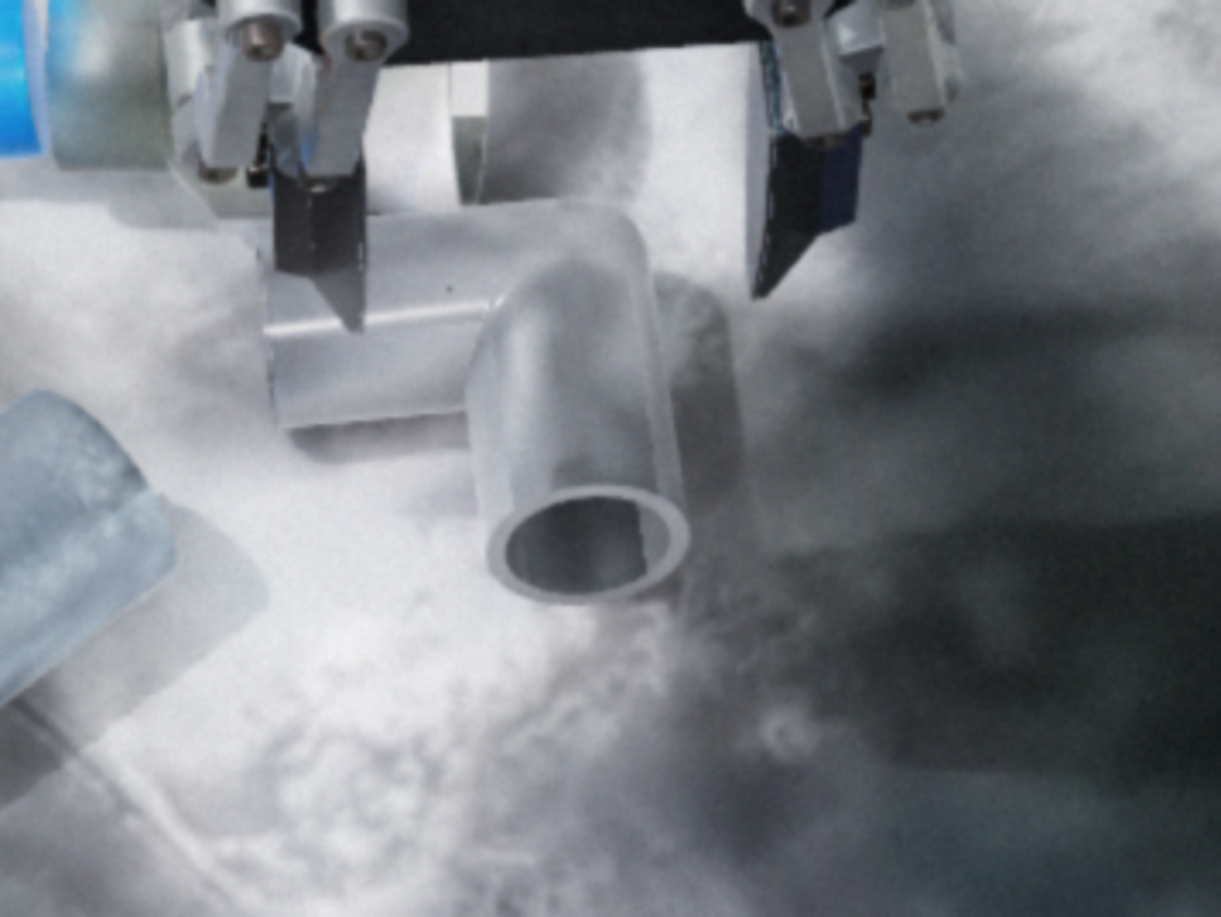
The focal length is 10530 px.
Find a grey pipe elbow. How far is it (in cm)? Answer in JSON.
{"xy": [572, 460], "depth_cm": 142.5}
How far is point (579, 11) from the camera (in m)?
1.29
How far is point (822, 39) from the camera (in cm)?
129.0
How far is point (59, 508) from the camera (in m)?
1.42
